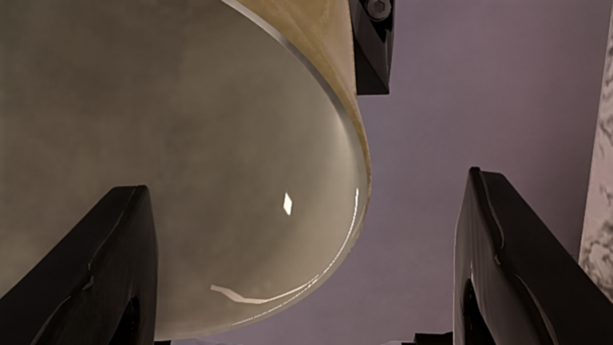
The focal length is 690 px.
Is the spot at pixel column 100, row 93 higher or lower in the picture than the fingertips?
higher

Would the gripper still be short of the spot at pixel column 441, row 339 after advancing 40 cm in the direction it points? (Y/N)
N

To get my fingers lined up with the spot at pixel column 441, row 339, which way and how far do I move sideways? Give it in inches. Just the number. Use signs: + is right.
+4.1

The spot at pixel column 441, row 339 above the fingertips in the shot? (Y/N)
N

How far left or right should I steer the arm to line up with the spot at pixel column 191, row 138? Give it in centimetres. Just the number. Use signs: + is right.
-2.3

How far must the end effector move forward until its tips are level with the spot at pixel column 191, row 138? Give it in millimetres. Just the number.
53

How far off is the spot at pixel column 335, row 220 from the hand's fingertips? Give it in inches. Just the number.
0.6

